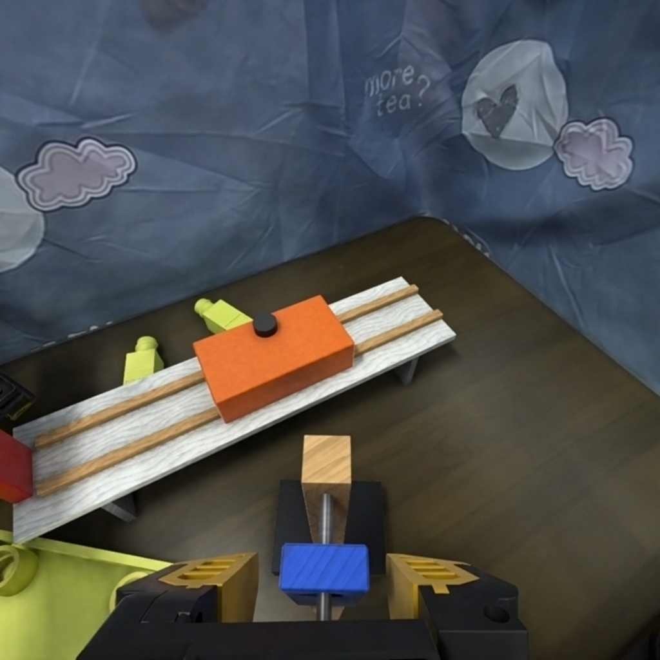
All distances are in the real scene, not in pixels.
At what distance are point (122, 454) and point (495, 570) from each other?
1.056 ft

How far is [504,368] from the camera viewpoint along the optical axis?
1.444 ft

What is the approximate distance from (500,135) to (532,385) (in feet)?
0.957

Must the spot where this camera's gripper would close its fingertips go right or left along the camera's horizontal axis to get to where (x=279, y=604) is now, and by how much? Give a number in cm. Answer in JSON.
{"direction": "left", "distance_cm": 3.7}

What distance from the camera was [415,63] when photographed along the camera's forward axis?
43.5 cm

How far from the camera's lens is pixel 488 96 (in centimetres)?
42.5

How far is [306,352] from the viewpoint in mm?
331

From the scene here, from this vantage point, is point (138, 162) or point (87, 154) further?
point (138, 162)

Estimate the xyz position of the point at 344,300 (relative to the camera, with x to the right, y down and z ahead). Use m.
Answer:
(0.016, -0.034, 0.426)

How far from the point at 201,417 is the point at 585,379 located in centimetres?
41.5

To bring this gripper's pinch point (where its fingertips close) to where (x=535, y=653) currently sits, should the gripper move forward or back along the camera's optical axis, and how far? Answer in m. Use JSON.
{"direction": "forward", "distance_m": 0.127}

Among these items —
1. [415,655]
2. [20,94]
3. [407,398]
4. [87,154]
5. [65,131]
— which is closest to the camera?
[415,655]

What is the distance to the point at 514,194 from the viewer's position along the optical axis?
0.466m

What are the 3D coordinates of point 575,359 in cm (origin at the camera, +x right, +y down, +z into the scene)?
(29.1, 3.5, 44.8)

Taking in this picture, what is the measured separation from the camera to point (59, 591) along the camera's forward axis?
30.2 cm

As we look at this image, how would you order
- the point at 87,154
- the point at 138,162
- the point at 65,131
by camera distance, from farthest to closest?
the point at 138,162 → the point at 87,154 → the point at 65,131

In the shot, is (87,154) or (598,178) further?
(598,178)

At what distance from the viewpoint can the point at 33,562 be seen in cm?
30.8

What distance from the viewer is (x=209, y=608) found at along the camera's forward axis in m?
0.093

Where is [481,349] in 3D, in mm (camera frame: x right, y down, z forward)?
(184, 23, 458)

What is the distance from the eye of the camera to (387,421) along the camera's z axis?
1.307ft

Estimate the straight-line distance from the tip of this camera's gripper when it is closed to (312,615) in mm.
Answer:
188

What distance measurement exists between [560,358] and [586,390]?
4.5 centimetres

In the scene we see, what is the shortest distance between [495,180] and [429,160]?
10.1 centimetres

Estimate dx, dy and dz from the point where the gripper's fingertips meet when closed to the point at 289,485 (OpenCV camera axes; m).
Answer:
(-0.032, 0.038, 0.180)

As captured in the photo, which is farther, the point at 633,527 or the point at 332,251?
the point at 332,251

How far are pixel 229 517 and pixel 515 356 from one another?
0.359 m
